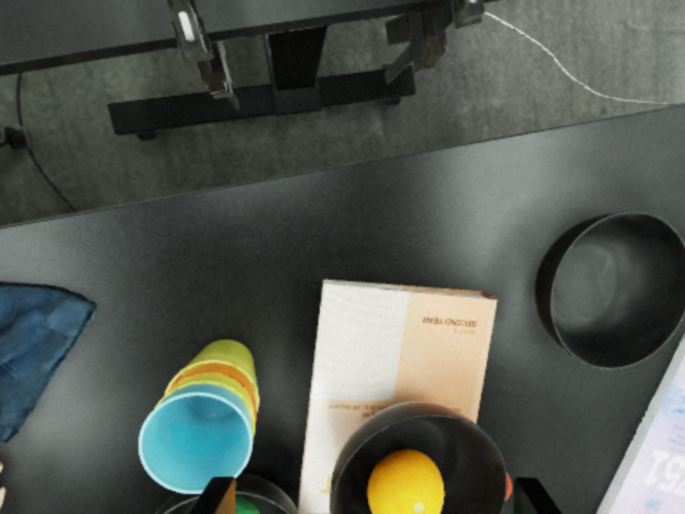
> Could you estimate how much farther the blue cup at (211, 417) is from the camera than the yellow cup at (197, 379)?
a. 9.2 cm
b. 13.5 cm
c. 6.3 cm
c.
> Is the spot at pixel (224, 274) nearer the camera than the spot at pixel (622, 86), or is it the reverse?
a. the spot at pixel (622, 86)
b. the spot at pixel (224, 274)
b.
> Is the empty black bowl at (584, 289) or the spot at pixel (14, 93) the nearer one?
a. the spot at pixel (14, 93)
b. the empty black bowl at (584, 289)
b.
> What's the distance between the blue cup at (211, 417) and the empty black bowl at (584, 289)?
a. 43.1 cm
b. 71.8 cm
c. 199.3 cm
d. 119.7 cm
a.
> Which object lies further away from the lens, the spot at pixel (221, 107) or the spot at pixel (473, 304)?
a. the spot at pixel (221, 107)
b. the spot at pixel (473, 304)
a.
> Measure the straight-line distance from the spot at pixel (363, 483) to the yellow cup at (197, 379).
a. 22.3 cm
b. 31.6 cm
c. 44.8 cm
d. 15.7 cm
a.
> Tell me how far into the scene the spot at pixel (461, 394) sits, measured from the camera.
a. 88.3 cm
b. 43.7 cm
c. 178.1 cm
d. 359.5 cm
b.
